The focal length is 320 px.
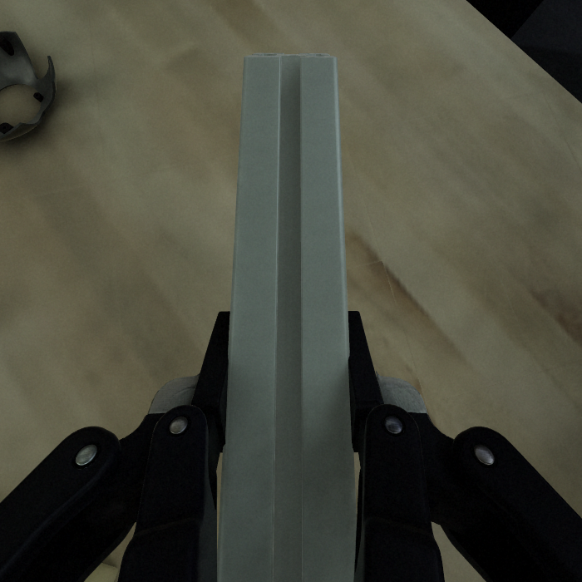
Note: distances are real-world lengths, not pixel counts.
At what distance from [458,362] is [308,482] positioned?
0.23 meters

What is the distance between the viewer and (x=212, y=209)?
28.7 cm

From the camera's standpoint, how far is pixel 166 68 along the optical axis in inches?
11.26

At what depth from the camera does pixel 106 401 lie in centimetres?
28.5

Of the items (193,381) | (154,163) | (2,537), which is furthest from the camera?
(154,163)

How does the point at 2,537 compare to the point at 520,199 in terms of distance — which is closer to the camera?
the point at 2,537

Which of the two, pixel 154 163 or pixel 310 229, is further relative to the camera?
pixel 154 163

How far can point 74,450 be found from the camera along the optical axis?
0.08m

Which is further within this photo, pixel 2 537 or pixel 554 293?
pixel 554 293

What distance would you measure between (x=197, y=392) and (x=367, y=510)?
4.8 centimetres

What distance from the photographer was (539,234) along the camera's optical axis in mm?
291

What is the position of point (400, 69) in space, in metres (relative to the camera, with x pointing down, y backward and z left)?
(-0.241, -0.290, -0.117)

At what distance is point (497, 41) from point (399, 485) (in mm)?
433

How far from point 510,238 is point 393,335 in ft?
0.47

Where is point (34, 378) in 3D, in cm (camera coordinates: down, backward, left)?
(5.7, -28.4, 20.4)

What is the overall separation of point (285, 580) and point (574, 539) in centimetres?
7.7

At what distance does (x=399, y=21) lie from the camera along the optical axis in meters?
0.29

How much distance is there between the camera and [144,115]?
0.937ft

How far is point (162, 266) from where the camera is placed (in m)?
0.29

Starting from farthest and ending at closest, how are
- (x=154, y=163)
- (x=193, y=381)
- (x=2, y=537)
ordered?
(x=154, y=163) > (x=193, y=381) > (x=2, y=537)

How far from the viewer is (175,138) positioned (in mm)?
286

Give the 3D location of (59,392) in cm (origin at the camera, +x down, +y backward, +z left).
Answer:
(6.8, -28.5, 18.2)

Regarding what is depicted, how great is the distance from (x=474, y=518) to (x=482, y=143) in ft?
1.07
